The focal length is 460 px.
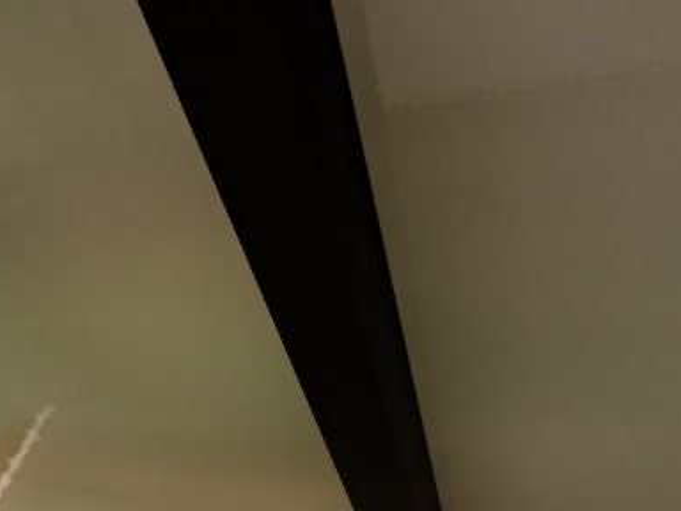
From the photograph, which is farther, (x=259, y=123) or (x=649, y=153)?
(x=649, y=153)

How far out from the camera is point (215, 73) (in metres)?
0.107

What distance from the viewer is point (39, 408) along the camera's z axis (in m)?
0.331

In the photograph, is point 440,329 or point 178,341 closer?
point 440,329

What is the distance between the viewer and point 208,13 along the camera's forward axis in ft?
0.326

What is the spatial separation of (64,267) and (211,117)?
16.5 cm

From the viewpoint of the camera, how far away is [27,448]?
0.376 meters

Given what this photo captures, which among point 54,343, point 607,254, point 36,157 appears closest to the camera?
point 607,254

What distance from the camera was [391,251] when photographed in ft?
0.608

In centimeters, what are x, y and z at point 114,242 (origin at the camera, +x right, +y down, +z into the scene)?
(-10.5, -0.6, 21.6)

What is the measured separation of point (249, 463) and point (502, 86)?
0.285m

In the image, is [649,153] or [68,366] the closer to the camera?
[649,153]

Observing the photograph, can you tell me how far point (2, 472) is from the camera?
0.420 metres

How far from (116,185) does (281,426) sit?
0.551 ft

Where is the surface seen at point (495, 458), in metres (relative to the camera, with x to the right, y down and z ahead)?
(0.086, 0.113, 0.254)

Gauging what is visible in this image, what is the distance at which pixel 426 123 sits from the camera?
152mm

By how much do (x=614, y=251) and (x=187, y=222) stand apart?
0.169m

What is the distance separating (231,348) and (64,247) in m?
0.094

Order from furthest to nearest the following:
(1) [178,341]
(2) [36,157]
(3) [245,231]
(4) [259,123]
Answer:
1. (1) [178,341]
2. (2) [36,157]
3. (3) [245,231]
4. (4) [259,123]

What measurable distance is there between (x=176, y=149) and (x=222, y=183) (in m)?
0.066

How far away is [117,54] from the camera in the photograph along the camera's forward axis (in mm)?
161

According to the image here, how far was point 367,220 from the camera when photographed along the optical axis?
0.162m

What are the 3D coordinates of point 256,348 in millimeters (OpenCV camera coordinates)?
(-44, 48, 240)
